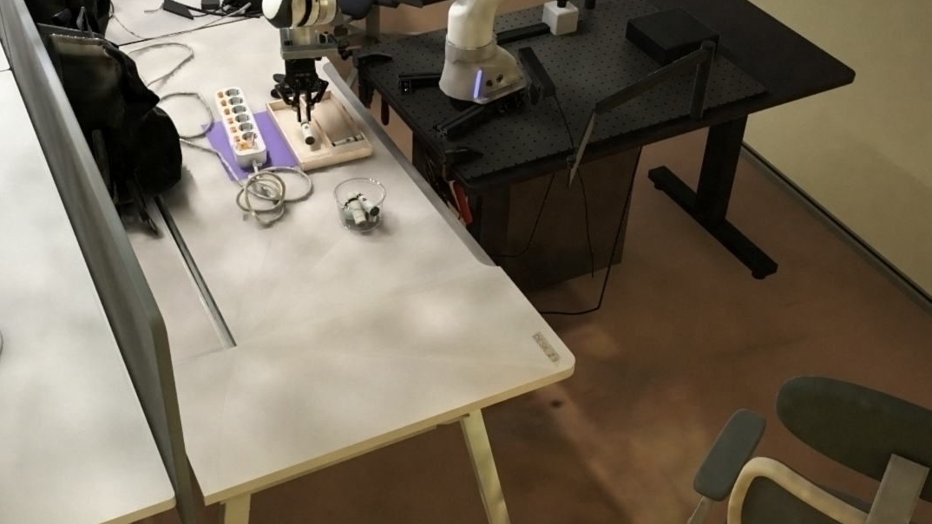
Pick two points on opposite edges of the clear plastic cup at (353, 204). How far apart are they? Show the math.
Real size: about 10.2 cm
Opposite edges: (336, 204), (382, 204)
Apparent size = 382 - 336 = 46 px
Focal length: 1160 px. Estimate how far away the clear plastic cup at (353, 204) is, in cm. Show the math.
Distance = focal length * real size / apparent size = 1160 * 10.2 / 46 = 257.2 cm
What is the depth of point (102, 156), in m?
2.517
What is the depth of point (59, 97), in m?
2.292
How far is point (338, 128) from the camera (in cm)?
292.1
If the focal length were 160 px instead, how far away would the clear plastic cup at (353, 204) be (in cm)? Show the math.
Distance = focal length * real size / apparent size = 160 * 10.2 / 46 = 35.5 cm
